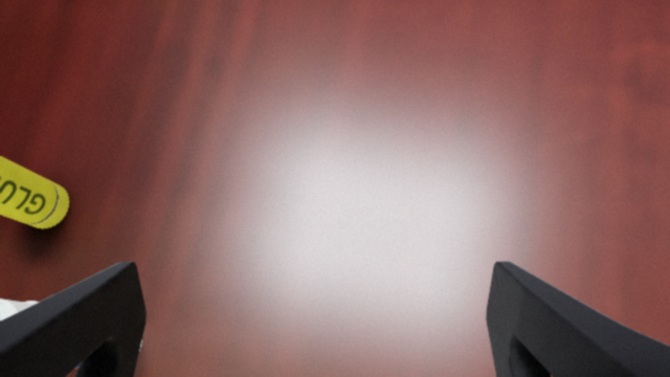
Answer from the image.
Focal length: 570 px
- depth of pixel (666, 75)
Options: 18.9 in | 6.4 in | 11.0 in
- 11.0 in
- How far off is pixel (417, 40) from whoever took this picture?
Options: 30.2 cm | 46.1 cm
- 30.2 cm
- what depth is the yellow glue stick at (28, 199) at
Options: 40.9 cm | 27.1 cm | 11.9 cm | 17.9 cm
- 27.1 cm
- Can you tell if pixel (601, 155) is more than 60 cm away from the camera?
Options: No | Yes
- No
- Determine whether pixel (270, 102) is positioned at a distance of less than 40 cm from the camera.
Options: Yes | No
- Yes
